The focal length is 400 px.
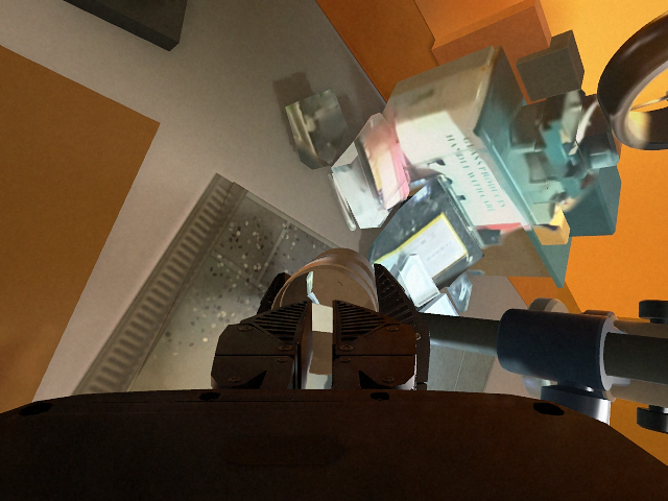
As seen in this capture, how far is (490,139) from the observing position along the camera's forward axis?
375 millimetres

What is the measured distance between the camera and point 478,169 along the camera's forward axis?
1.346ft

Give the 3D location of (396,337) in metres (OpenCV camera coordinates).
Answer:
(0.021, 0.030, 0.136)

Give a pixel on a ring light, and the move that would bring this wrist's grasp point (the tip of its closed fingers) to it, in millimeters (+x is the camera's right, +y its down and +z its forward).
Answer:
(641, 52), offset (226, -179, 94)

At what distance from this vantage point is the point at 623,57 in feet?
0.98

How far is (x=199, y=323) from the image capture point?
300 millimetres

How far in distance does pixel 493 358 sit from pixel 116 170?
603 millimetres

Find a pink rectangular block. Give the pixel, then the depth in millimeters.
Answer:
(386,172), 404 millimeters

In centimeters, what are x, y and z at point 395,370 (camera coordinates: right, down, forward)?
(1.6, 3.2, 10.7)

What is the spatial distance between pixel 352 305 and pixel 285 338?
0.171 feet

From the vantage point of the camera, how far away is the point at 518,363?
1.067 ft

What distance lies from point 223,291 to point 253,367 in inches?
8.53

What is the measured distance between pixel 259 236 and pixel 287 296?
0.11 m

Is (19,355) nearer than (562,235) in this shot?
Yes

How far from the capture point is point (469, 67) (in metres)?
0.40

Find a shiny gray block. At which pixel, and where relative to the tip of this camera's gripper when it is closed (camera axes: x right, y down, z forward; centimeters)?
[318,113], offset (-0.8, -16.0, 16.5)

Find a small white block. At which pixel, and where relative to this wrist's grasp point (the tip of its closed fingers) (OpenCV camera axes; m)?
(358, 183), offset (0.030, -0.104, 0.200)

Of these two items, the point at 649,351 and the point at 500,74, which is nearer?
the point at 649,351

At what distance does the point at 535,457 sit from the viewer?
0.04 m

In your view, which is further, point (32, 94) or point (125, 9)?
point (125, 9)

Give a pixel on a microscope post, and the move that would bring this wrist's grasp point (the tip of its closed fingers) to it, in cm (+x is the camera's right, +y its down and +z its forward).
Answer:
[631, 353], offset (21.4, 3.4, 8.7)

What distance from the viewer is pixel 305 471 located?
1.58 inches
